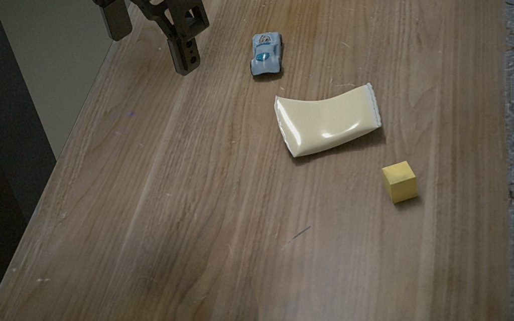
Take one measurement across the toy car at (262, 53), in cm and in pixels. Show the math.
True size ≈ 3.1 cm
Endpoints: (252, 53), (280, 53)
Apparent size = 280 - 252 = 28 px
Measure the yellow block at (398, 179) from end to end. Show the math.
True size ≈ 3.4 cm
Endpoints: (394, 164), (405, 199)
Apparent size = √((405 - 394)² + (199 - 164)²) = 37 px
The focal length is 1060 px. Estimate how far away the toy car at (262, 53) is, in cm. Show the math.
Distance = focal length × true size / apparent size = 1060 × 3.1 / 28 = 117.4 cm
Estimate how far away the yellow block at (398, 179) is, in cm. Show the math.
Distance = focal length × true size / apparent size = 1060 × 3.4 / 37 = 97.4 cm
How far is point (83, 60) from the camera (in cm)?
281.0
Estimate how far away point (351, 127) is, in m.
1.05
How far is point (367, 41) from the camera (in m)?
1.19
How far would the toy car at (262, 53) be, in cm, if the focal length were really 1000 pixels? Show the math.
Distance = focal length × true size / apparent size = 1000 × 3.1 / 28 = 110.7 cm
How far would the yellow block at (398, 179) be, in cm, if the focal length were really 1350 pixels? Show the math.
Distance = focal length × true size / apparent size = 1350 × 3.4 / 37 = 124.1 cm
